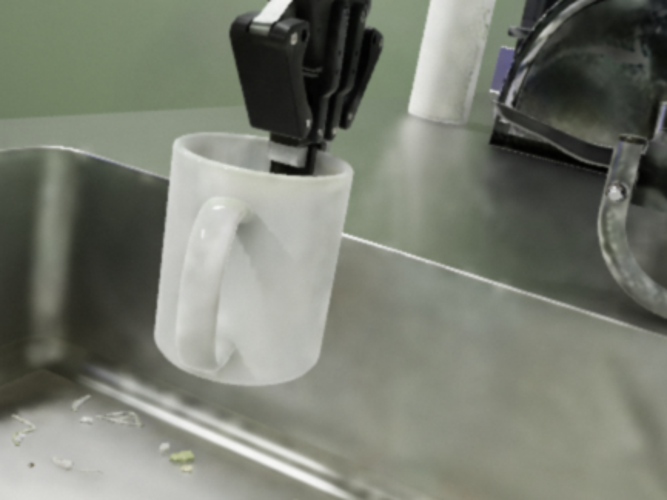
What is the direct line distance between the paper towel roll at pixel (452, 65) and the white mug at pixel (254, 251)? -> 0.805 meters
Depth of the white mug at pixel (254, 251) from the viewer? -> 0.352 meters
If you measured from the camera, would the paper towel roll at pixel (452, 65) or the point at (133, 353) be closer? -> The point at (133, 353)
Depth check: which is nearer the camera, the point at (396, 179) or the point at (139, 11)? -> The point at (396, 179)
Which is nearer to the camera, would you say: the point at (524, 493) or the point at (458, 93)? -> The point at (524, 493)
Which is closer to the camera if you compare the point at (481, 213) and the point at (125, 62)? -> The point at (481, 213)
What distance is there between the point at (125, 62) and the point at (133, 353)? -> 1.816 meters
